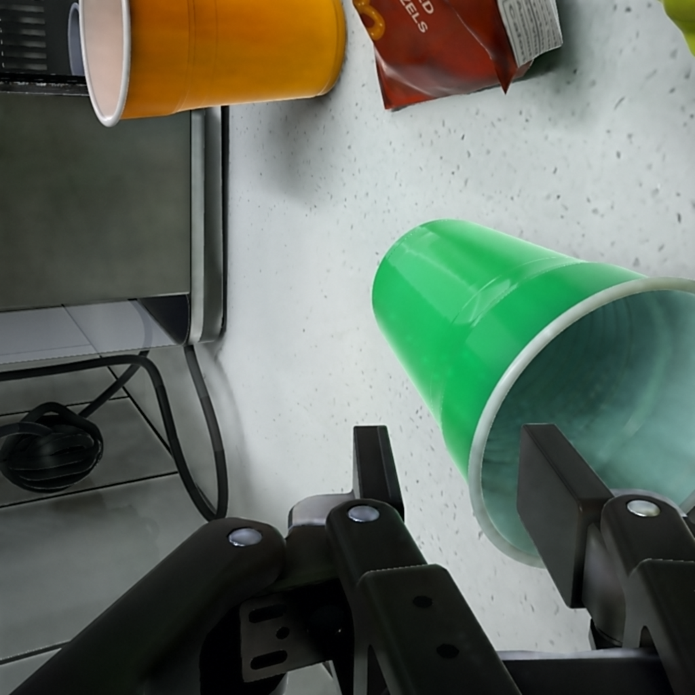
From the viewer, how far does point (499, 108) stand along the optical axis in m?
0.317

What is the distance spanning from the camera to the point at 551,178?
11.66 inches

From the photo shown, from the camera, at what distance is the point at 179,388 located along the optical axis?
2.481ft

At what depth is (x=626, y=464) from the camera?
0.262m

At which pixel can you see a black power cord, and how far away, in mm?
[62, 450], 650 mm

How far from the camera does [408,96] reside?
0.363 m

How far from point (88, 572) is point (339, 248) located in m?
0.336

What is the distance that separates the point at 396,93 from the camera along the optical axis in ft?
1.200

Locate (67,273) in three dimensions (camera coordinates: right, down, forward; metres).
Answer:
(-0.191, -0.050, 0.546)

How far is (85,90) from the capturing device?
661 millimetres

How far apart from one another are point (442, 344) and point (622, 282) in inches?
2.21

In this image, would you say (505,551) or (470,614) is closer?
(470,614)

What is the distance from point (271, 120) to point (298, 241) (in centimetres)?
8.1

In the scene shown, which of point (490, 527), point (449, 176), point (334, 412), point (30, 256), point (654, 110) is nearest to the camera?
point (490, 527)

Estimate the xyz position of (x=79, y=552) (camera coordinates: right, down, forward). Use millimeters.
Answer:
(-212, 161, 630)

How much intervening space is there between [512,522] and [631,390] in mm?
65

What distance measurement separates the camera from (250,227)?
55.6 centimetres

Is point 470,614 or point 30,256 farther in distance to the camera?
point 30,256
